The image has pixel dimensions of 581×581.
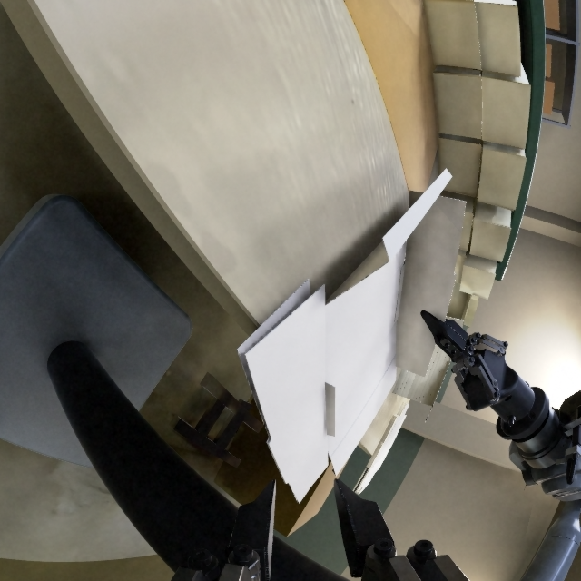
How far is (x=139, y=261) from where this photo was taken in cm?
91.5

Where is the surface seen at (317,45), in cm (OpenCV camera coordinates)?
(1.1, -10.0, 9.3)

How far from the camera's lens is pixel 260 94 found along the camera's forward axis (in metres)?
0.08

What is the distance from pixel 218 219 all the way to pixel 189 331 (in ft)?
2.70

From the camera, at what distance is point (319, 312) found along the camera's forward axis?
135 mm

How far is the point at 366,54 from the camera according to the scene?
12.3 cm

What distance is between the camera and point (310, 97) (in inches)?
3.94

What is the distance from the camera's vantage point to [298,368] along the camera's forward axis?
138mm

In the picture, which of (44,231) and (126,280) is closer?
(44,231)

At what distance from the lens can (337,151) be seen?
12.7 cm

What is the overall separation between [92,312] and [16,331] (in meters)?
0.19

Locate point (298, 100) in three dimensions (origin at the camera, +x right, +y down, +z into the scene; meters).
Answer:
(0.003, -0.071, 0.096)

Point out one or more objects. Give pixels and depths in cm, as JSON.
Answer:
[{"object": "box", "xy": [497, 240], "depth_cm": 32.9}, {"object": "brown paper sheet", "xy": [402, 58], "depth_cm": 16.1}]

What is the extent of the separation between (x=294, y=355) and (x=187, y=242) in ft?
0.24

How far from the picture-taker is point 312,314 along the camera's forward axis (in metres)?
0.13

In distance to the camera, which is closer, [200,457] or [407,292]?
[407,292]

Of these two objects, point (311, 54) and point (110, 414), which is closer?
point (311, 54)

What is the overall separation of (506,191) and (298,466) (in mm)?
363
